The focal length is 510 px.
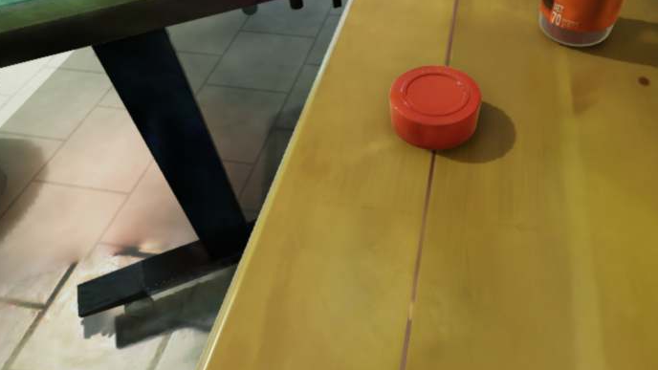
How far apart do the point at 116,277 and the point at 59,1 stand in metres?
0.67

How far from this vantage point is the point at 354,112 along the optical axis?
311mm

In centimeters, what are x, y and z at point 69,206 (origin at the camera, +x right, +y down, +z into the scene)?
(-67.9, 5.3, 146.2)

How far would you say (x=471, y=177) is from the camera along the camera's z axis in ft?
0.88

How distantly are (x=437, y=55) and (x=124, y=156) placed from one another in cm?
138.8

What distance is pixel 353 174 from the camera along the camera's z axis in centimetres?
28.0

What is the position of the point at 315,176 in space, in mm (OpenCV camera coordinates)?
(-7, -5, 282)

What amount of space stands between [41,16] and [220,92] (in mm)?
1052

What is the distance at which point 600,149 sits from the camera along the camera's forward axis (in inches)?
10.67

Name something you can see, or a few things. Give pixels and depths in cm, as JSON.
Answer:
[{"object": "bottle", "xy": [584, 11], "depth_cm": 30.3}]

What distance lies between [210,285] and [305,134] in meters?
1.02

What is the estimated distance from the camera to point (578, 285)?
0.22m

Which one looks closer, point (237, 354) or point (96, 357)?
point (237, 354)

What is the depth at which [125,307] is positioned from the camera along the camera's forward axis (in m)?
1.19

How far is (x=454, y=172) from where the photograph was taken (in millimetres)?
273

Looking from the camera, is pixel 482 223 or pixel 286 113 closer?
pixel 482 223

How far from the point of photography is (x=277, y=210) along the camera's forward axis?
27.1 cm

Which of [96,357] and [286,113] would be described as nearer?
[96,357]
